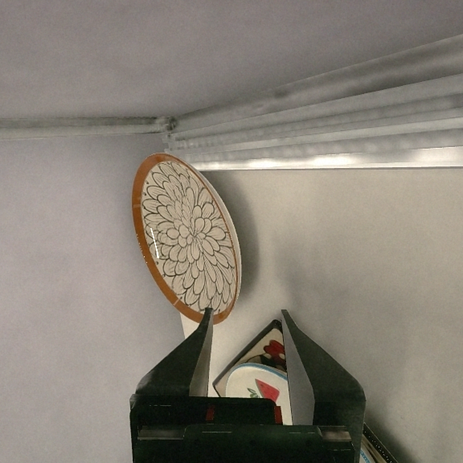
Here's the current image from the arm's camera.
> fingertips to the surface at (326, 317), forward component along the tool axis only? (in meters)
Around 0.045 m.
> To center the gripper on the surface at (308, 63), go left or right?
Right.
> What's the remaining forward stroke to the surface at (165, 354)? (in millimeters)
Around 282 mm.
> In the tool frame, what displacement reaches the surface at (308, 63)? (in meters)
Right by 0.046 m, up by 0.187 m, forward by 0.041 m.
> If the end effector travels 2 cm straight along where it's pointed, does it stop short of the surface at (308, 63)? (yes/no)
Yes.
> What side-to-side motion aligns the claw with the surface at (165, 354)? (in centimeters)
Left by 14.2 cm.
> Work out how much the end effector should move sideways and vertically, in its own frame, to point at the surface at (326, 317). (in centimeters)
Right by 7.2 cm, down by 1.6 cm.
